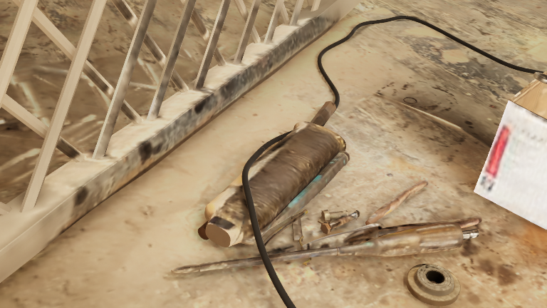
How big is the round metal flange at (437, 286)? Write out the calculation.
Actual size ≈ 5.7 cm
Opposite edges: (406, 276), (459, 293)
Size in the image = sqrt((459 - 406)^2 + (293 - 276)^2) = 56 px
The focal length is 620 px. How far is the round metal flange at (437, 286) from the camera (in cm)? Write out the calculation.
Depth = focal length * actual size / size in the image = 620 * 5.7 / 56 = 63.1 cm
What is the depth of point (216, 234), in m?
0.694
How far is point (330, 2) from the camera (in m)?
1.138
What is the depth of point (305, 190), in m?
0.780
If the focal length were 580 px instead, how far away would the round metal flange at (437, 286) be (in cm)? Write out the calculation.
Depth = focal length * actual size / size in the image = 580 * 5.7 / 56 = 59.0 cm
